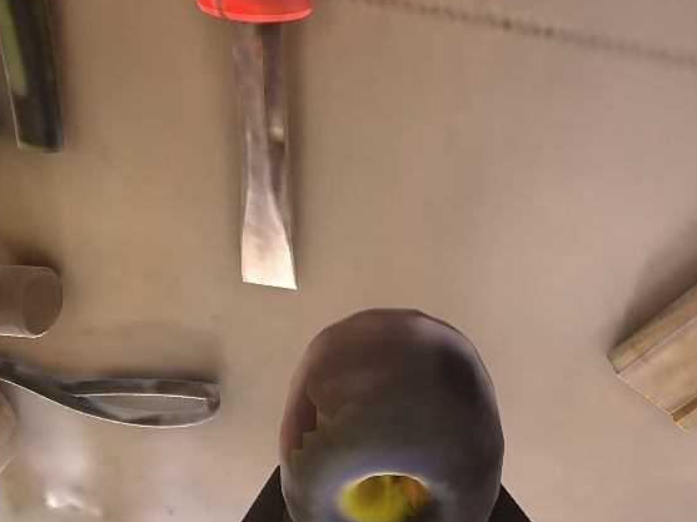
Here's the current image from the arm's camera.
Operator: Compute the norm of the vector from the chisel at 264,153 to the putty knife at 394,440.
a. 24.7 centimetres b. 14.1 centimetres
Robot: b
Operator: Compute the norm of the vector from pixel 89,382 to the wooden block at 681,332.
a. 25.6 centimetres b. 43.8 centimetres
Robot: a
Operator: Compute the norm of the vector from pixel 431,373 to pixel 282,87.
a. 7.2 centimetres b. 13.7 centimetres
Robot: b
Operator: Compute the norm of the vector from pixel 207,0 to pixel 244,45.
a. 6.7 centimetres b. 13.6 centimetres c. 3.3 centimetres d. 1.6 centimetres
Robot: d
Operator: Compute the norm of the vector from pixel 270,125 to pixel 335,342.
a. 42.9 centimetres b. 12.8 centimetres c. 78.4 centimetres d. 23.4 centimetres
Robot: b
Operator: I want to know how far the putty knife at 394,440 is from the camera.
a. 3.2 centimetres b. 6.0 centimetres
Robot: b
